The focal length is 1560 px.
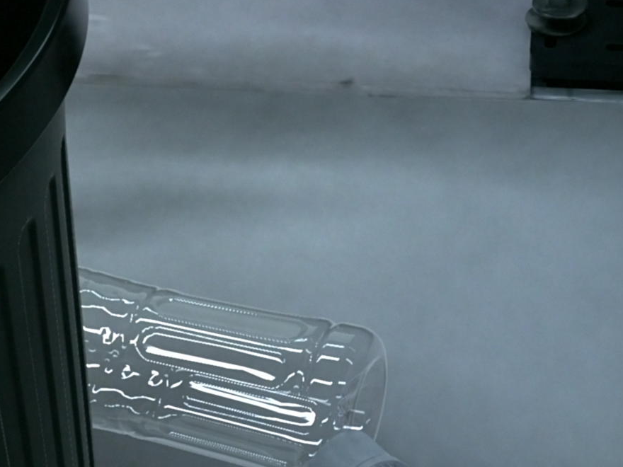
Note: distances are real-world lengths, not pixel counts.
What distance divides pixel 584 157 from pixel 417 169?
78 mm

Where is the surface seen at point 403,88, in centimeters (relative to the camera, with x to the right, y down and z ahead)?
(4.6, -7.2, 78.4)

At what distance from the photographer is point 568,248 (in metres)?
0.688

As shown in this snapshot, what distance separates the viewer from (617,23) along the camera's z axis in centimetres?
79.7

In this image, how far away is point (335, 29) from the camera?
82.8 centimetres

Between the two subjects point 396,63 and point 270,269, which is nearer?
point 270,269

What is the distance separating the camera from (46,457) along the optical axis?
40.8 cm

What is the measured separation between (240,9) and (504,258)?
0.243 meters

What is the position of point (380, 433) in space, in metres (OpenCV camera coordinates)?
(0.027, 0.078, 0.610)

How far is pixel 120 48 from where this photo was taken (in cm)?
82.4

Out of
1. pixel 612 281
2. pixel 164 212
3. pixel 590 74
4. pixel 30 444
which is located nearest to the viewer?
pixel 30 444

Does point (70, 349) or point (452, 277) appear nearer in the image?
point (70, 349)

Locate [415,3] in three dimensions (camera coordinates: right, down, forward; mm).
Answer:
(56, -123, 843)

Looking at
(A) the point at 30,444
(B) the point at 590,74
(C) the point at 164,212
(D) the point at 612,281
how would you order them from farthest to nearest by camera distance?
(B) the point at 590,74 > (C) the point at 164,212 > (D) the point at 612,281 > (A) the point at 30,444

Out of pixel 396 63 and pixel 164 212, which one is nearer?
pixel 164 212

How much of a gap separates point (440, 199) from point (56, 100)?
1.299ft

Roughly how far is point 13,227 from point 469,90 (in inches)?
18.12

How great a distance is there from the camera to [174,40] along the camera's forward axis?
82.7 cm

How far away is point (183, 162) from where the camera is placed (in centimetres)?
74.7

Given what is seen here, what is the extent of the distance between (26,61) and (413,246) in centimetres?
38.2

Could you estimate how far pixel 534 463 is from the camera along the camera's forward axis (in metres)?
0.596

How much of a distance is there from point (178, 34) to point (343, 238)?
19.1 cm

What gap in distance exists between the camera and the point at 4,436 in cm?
38.0
